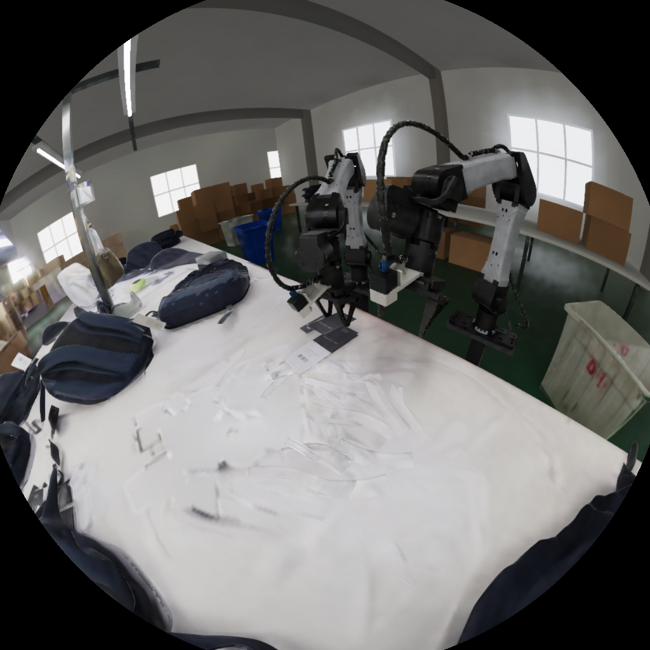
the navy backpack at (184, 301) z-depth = 726 mm
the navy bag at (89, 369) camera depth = 461 mm
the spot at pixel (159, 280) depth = 1320 mm
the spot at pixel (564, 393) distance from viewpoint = 821 mm
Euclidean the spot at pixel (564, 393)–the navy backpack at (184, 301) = 1906 mm
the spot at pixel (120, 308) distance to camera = 888 mm
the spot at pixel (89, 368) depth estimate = 463 mm
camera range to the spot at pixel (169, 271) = 1453 mm
